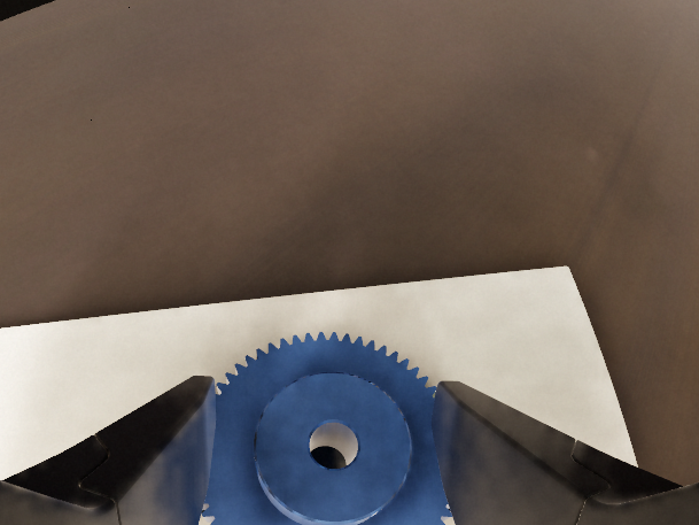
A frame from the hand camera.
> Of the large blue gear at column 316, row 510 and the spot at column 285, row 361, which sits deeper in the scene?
spot at column 285, row 361
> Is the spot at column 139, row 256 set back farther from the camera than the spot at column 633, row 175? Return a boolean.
false
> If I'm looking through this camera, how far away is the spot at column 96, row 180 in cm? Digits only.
17.8
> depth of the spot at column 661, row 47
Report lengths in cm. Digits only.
27.6
